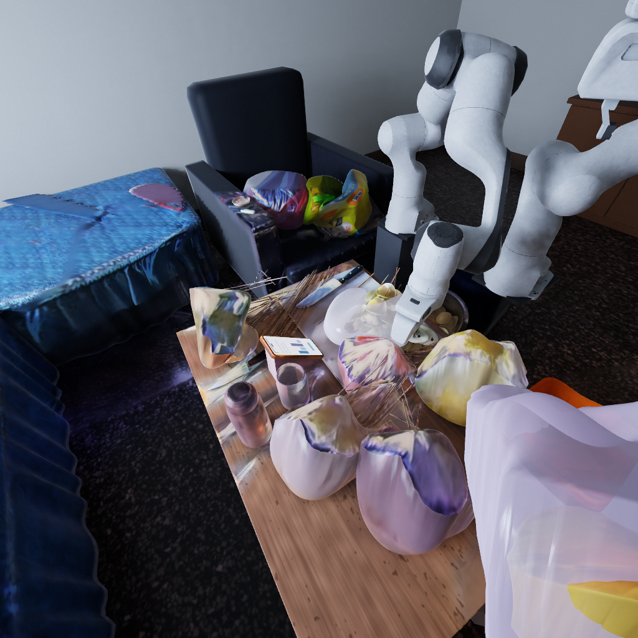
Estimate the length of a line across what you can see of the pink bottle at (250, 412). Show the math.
Real size ~ 7.1 cm
Edges: (231, 422), (264, 406)
Size in the image = sqrt((264 - 231)**2 + (422 - 406)**2) = 37 px
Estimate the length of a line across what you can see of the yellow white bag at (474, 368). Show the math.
Real size ~ 22.2 cm
Edges: (423, 401), (514, 343)
Size in the image = sqrt((514 - 423)**2 + (401 - 343)**2) = 108 px
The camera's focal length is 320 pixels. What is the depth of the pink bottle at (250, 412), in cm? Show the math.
Depth = focal length * real size / size in the image = 320 * 7.1 / 37 = 61.4 cm
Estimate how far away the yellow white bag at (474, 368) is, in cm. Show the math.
Depth = focal length * real size / size in the image = 320 * 22.2 / 108 = 65.8 cm
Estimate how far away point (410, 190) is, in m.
1.11
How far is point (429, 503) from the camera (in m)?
0.43
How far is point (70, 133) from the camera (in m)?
1.61
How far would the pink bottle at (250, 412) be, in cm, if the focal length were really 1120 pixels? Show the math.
Depth = focal length * real size / size in the image = 1120 * 7.1 / 37 = 214.9 cm
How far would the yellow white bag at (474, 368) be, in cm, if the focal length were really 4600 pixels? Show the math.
Depth = focal length * real size / size in the image = 4600 * 22.2 / 108 = 945.6 cm
